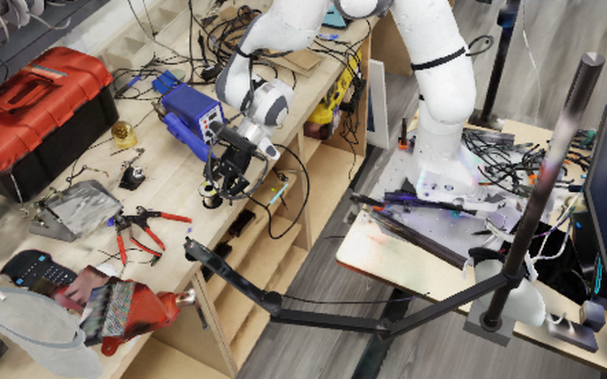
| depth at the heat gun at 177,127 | 1.49 meters |
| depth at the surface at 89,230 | 1.39 meters |
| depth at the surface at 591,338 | 1.15 meters |
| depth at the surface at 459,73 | 1.12 meters |
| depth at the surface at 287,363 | 2.13 meters |
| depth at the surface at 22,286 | 1.28 meters |
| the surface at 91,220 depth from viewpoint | 1.40 meters |
